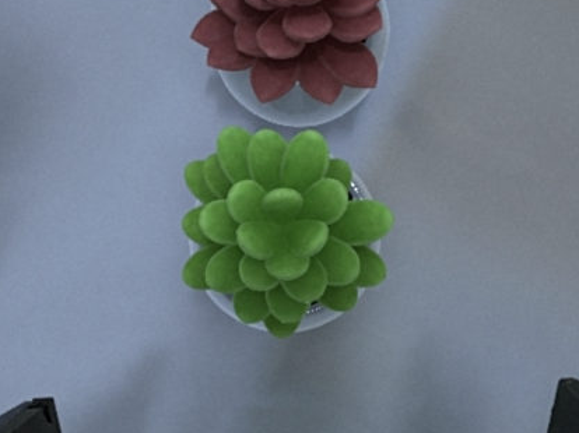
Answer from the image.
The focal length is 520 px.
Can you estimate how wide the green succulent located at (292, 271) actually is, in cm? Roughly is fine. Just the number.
5
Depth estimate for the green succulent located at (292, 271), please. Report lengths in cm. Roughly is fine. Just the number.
13
